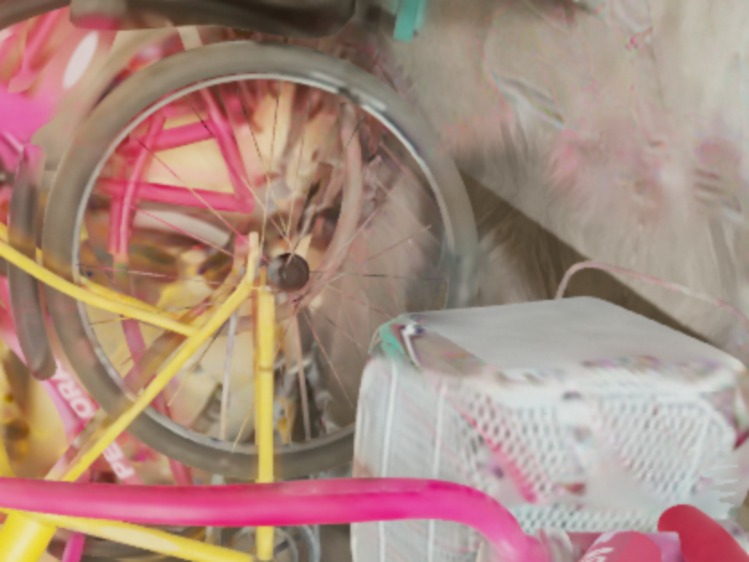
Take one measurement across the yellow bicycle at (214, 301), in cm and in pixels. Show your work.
Real span ≈ 53.4 cm
Endpoints: (193, 48), (229, 477)
Apparent span = sqrt((229 - 193)^2 + (477 - 48)^2) = 431 px
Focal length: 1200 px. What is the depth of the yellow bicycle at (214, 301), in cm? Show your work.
Depth = focal length * real span / apparent span = 1200 * 53.4 / 431 = 148.7 cm
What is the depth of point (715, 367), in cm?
80.3
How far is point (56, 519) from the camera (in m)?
1.481
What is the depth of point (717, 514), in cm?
81.1
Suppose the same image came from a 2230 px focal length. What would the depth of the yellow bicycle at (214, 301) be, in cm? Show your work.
Depth = focal length * real span / apparent span = 2230 * 53.4 / 431 = 276.3 cm
